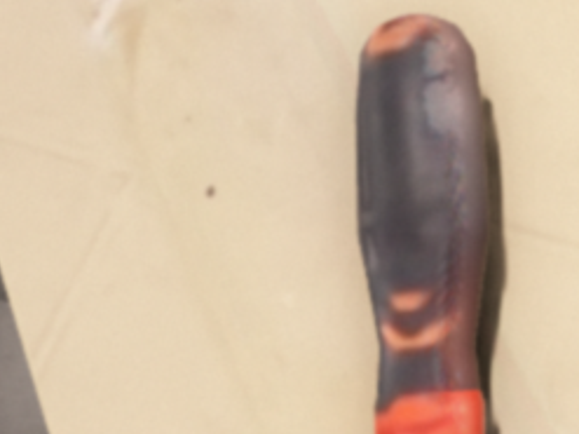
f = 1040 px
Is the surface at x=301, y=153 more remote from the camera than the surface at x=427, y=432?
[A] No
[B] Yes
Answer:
[B] Yes
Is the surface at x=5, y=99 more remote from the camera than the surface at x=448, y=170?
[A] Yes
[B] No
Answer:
[A] Yes
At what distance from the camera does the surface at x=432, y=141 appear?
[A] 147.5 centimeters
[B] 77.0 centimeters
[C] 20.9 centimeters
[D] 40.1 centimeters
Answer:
[C] 20.9 centimeters
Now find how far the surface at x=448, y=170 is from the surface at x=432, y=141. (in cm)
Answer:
0.7 centimeters.
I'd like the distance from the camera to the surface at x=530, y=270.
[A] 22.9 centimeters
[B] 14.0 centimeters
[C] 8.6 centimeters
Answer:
[A] 22.9 centimeters
